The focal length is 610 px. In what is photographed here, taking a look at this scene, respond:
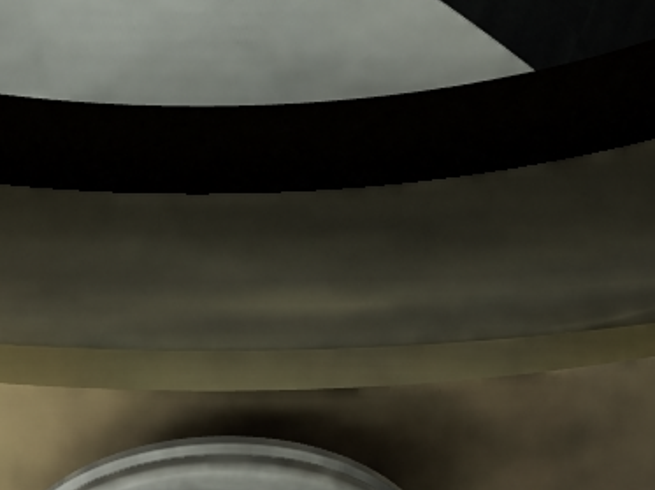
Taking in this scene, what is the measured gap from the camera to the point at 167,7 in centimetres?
12.4

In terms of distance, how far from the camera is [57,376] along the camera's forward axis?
0.084 meters

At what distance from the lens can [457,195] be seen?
0.064 ft

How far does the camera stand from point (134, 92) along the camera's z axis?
12.4 cm

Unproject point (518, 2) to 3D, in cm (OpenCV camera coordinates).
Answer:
(31.8, -37.5, 89.7)

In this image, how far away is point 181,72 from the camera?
0.126 meters

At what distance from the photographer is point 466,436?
14.4 cm

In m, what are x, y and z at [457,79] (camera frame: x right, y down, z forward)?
(0.031, -0.038, 0.138)

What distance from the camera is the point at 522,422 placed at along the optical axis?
0.483 feet

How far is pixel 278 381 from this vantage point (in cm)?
9.0

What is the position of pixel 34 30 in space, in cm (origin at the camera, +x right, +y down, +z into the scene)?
(-6.4, -4.8, 11.8)

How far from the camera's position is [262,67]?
129 mm

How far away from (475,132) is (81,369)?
0.080 m
